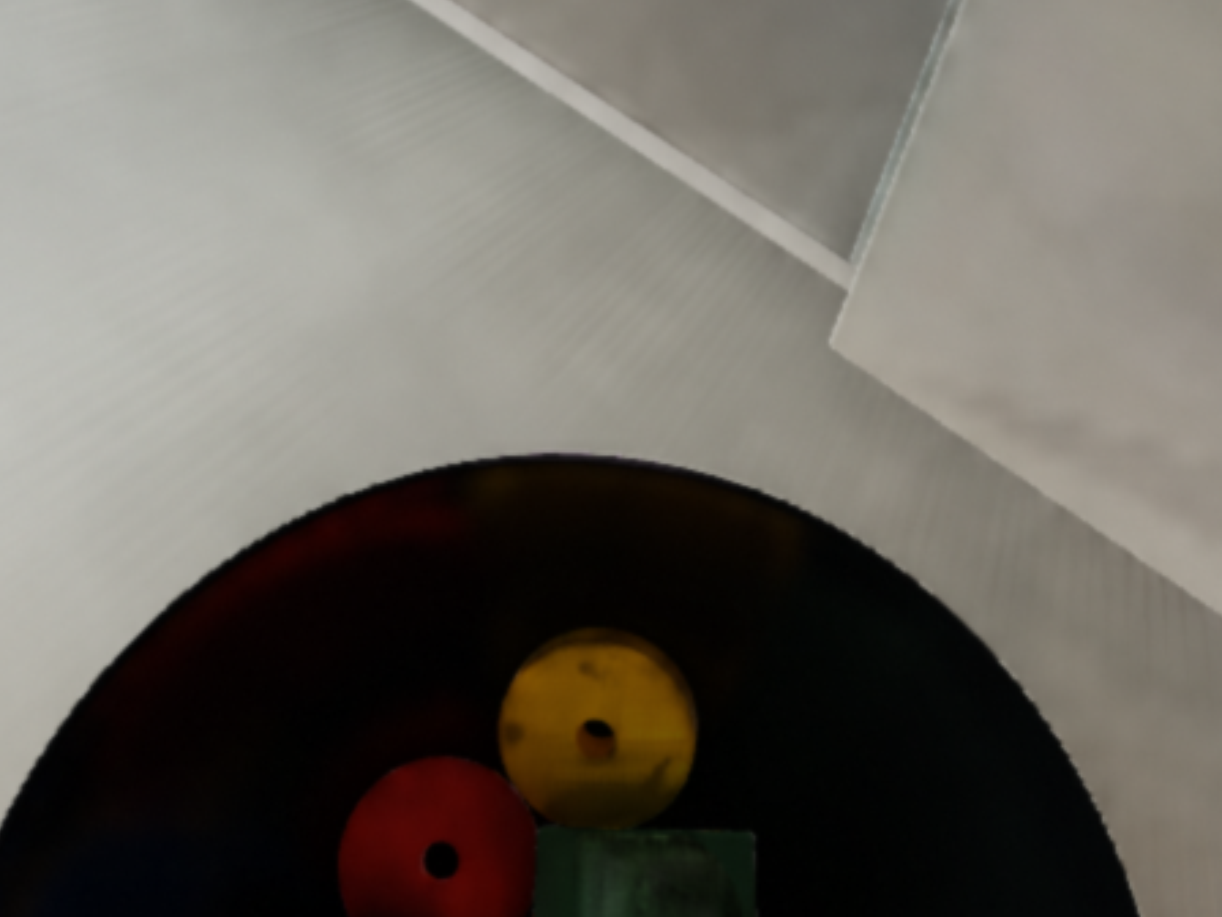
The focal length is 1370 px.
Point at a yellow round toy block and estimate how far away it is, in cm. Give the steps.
Position in the image: (628, 680)
Edge pixels: (499, 728), (694, 728)
Size in pixels = 694 − 499 = 195 px
True size ≈ 3.6 cm
Distance from the camera = focal length × true size ÷ size in pixels = 1370 × 3.6 ÷ 195 = 25.3 cm
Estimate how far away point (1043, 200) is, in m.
0.165
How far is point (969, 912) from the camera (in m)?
0.234
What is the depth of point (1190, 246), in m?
0.154
